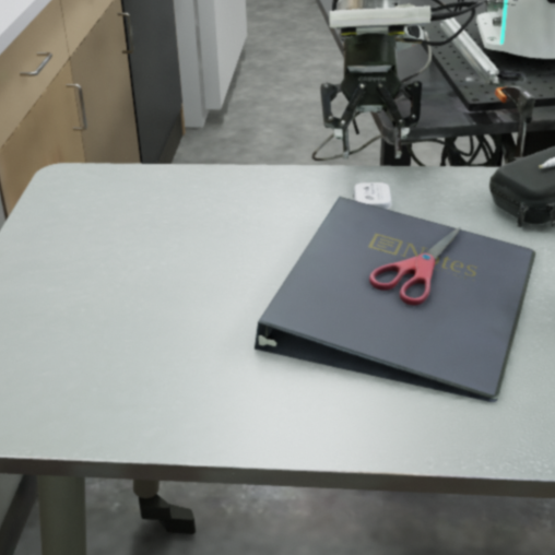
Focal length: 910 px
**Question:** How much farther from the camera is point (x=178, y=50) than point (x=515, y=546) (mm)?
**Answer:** 1352 mm

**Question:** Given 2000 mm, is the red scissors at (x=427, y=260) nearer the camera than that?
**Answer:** Yep

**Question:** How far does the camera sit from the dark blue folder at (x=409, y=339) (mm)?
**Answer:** 985 mm

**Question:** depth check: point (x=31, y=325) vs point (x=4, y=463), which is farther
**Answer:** Point (x=31, y=325)

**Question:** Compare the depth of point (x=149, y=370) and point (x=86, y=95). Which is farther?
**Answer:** Point (x=86, y=95)

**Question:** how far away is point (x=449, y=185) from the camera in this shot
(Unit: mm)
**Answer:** 1298 mm

